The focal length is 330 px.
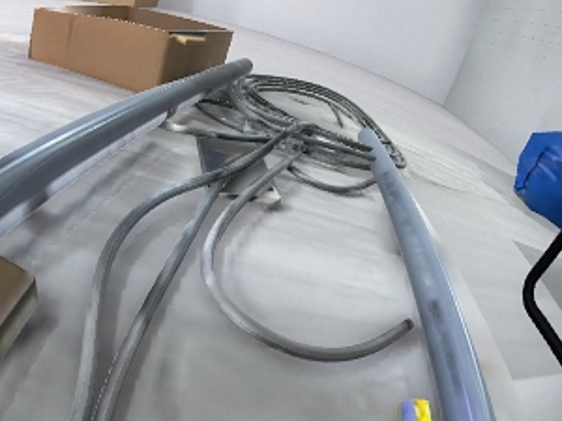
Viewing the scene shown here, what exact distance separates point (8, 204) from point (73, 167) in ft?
0.207

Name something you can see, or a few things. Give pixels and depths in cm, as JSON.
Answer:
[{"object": "long gray pipe", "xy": [450, 337], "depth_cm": 19.3}, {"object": "cardboard box", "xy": [102, 30], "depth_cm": 38.4}]

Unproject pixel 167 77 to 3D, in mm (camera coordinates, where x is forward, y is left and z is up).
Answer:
(448, 165, 198)

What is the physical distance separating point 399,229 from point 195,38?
1.381ft

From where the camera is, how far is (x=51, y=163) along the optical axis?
182 mm

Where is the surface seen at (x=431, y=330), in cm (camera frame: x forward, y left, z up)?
(20.8, -10.7, -8.3)

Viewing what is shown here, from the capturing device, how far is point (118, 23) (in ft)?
1.233

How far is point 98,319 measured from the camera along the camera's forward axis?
0.142m

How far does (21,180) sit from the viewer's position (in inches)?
6.23

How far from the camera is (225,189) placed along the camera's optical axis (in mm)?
286

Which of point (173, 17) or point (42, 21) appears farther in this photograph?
point (173, 17)

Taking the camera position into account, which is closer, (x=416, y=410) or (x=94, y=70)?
(x=416, y=410)

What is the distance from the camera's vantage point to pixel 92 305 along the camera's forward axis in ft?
0.477

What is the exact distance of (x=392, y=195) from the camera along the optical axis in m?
0.354

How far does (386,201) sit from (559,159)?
0.628m

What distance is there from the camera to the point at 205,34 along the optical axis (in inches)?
19.85

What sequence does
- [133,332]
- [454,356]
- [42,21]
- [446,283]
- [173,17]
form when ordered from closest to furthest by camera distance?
[133,332] < [454,356] < [446,283] < [42,21] < [173,17]

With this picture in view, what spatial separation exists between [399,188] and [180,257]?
0.257 m
